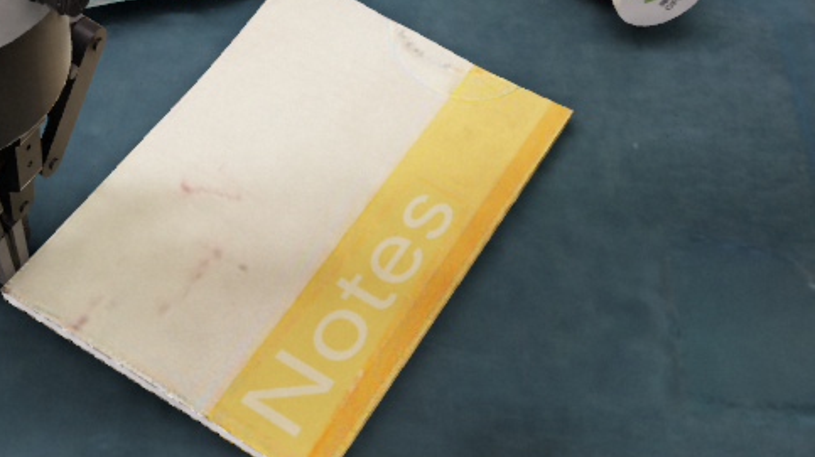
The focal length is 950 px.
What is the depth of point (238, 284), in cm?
36.6
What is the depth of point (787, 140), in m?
0.414
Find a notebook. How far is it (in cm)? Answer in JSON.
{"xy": [383, 145], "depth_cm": 40.1}
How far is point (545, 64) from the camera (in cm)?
43.6
